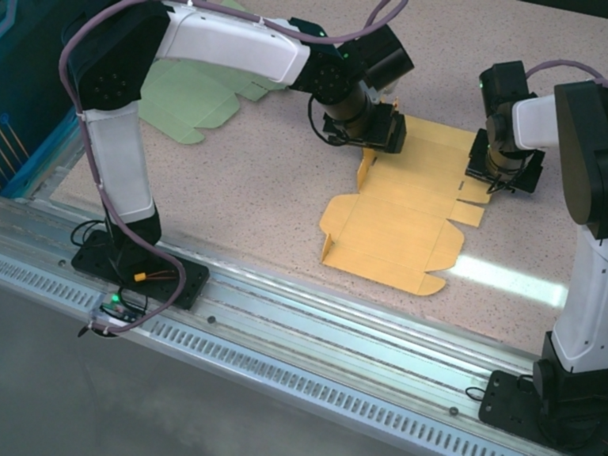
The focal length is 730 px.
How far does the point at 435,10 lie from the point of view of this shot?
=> 1.362 metres
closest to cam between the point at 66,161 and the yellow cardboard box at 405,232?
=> the yellow cardboard box at 405,232
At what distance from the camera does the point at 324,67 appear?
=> 0.838 metres
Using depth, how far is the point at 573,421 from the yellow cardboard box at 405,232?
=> 0.373 metres
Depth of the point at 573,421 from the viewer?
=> 0.804 metres
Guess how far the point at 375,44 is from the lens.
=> 0.882 metres
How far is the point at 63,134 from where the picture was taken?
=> 1.311 metres
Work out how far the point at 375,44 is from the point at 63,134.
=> 0.673 metres
